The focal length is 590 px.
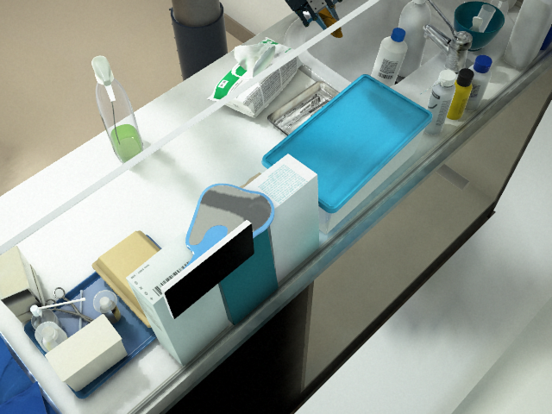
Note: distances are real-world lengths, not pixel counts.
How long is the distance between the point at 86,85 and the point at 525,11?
2026mm

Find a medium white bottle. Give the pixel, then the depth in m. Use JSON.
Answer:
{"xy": [396, 56], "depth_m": 1.529}

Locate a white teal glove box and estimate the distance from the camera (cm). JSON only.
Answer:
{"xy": [285, 188], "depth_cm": 101.4}

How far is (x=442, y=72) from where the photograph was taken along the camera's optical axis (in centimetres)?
126.1

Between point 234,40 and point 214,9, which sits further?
point 234,40

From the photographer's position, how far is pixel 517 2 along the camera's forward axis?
5.394 ft

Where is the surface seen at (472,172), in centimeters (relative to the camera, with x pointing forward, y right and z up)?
(220.3, 73.5, 12.8)

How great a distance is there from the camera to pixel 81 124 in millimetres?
2624

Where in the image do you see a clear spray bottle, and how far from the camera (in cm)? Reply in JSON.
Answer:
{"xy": [116, 119], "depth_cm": 121.3}

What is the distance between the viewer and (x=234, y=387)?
127.9cm

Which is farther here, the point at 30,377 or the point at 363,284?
the point at 363,284

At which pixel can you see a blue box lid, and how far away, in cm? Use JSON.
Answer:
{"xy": [351, 134], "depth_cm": 121.7}

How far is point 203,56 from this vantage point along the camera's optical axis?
177.4 centimetres

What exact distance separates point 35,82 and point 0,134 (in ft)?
1.110

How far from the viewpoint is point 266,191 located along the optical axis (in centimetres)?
101.4

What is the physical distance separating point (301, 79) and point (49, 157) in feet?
4.801

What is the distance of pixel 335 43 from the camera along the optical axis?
166.3cm

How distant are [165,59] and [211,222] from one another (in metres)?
2.085

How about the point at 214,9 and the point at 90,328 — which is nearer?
the point at 90,328

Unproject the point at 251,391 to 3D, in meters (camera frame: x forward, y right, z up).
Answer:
(1.397, -0.058, -0.438)

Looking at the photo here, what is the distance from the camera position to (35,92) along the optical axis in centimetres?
274.1

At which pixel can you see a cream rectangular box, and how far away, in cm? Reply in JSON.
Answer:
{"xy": [81, 365], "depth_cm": 99.3}
